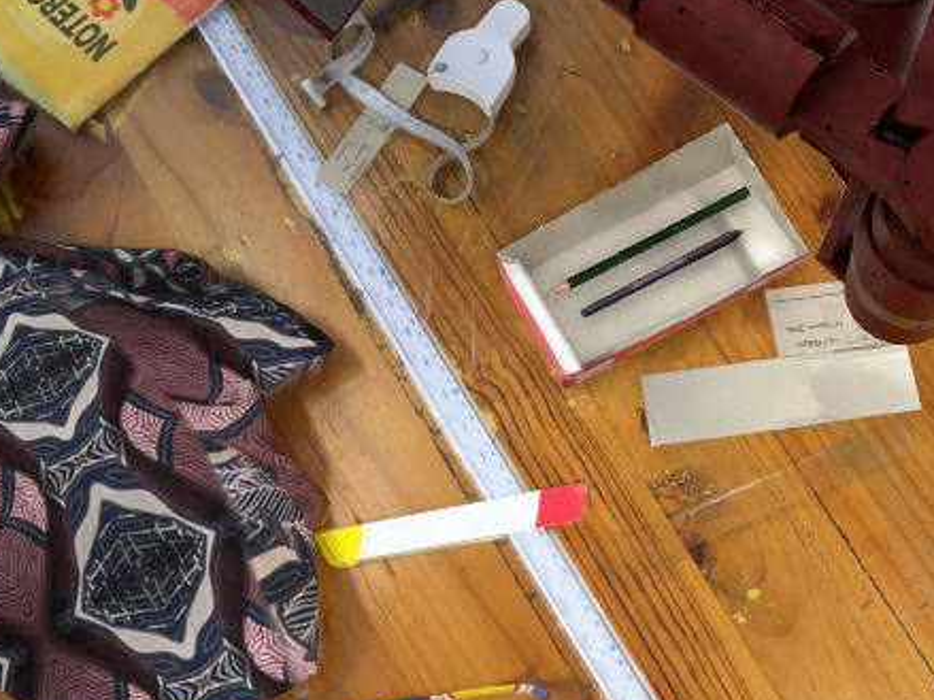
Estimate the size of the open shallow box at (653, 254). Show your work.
Actual size ≈ 19.7 cm
Edge pixels: (527, 326), (769, 189)
Size in pixels = sqrt((769 - 527)^2 + (326 - 189)^2) = 278 px
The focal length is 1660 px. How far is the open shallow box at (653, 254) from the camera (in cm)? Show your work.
Distance from the camera = focal length * actual size / size in pixels = 1660 * 19.7 / 278 = 117.6 cm
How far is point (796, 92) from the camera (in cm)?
80.7
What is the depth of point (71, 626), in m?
1.02
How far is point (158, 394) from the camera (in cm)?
103.7
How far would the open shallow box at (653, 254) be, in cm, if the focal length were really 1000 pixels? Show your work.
Distance from the camera = focal length * actual size / size in pixels = 1000 * 19.7 / 278 = 70.9 cm
